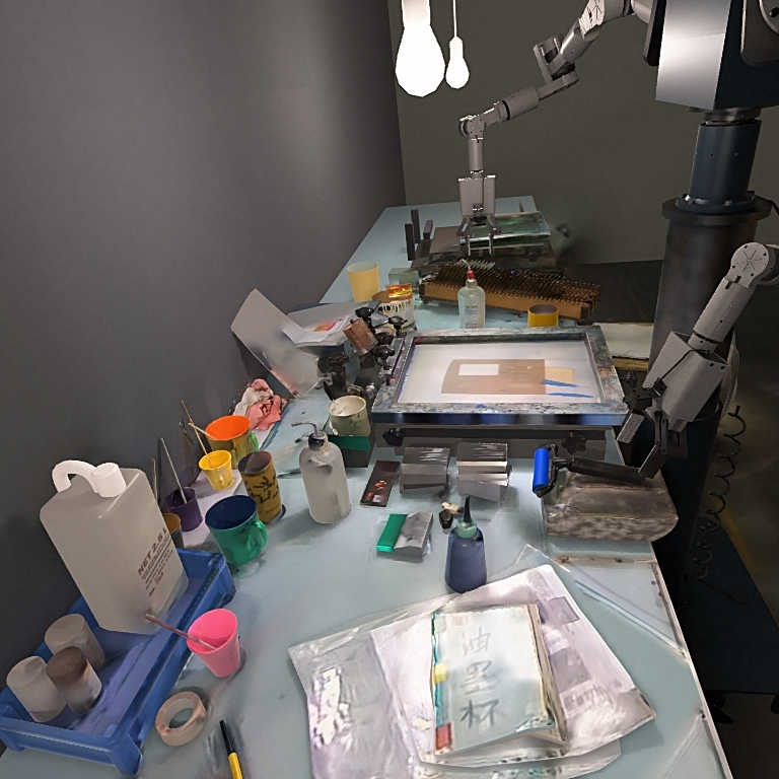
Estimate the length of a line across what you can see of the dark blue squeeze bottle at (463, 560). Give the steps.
Real size ≈ 6.0 cm
Edges: (446, 560), (485, 560)
Apparent size = 485 - 446 = 39 px
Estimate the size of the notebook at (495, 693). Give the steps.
Real size ≈ 18.1 cm
Edges: (488, 607), (500, 743)
Apparent size = sqrt((500 - 488)^2 + (743 - 607)^2) = 137 px
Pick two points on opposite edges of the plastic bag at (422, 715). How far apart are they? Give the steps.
Real size ≈ 41.1 cm
Edges: (311, 758), (606, 645)
Apparent size = sqrt((606 - 311)^2 + (758 - 645)^2) = 316 px
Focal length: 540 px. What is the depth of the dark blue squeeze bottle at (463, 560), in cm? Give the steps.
Distance = focal length * real size / apparent size = 540 * 6.0 / 39 = 83.1 cm
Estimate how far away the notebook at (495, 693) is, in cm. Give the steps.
Distance = focal length * real size / apparent size = 540 * 18.1 / 137 = 71.3 cm
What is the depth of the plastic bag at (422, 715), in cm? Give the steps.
Distance = focal length * real size / apparent size = 540 * 41.1 / 316 = 70.2 cm
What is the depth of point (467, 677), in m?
0.720
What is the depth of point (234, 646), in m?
0.756
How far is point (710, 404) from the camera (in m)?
1.046
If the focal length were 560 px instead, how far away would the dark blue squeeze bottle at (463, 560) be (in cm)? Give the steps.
Distance = focal length * real size / apparent size = 560 * 6.0 / 39 = 86.2 cm
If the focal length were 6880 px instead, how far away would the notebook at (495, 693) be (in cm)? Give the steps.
Distance = focal length * real size / apparent size = 6880 * 18.1 / 137 = 909.0 cm
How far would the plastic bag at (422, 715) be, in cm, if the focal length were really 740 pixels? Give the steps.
Distance = focal length * real size / apparent size = 740 * 41.1 / 316 = 96.2 cm
